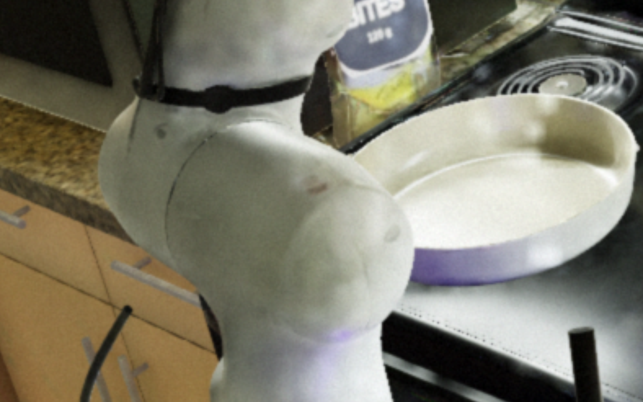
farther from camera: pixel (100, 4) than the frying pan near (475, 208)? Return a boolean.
true
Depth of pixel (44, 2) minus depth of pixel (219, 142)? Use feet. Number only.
3.7
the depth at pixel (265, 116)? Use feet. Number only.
3.5
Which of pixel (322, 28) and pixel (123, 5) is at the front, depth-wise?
pixel (322, 28)
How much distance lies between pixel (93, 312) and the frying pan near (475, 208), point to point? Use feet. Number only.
2.5
